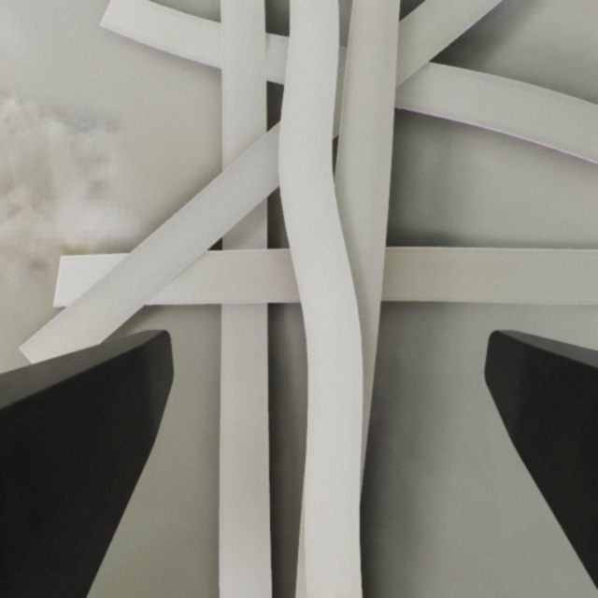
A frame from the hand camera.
The camera sees the point at <240, 532> at a depth of 6.1 inches.
The point at <326, 528> has a depth from the camera of 5.7 inches.
The nearer to the camera, of the point at <101, 526> and the point at <580, 126>, is the point at <101, 526>.
The estimated depth of the white strip located at <321, 234> from the camera is 6.1 inches.
The point at <305, 132> has a depth from the camera of 6.3 inches.
